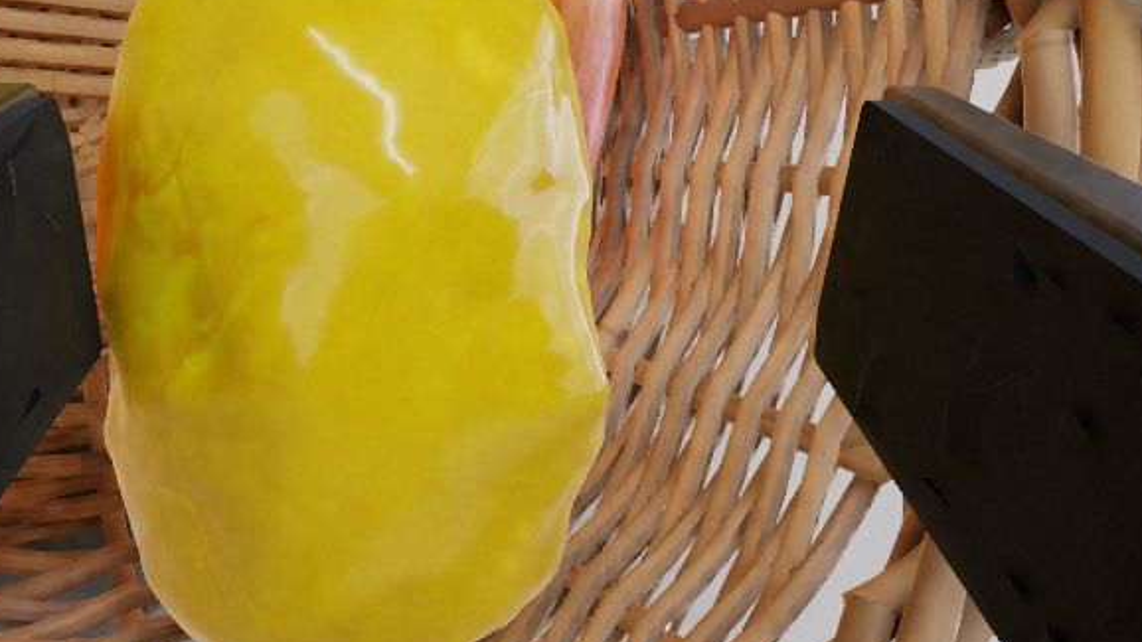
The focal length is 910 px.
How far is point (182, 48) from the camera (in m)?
0.08
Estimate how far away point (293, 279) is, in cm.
7.2
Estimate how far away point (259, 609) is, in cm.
8.0
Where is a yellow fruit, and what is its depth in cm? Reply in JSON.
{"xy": [356, 283], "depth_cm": 7.2}
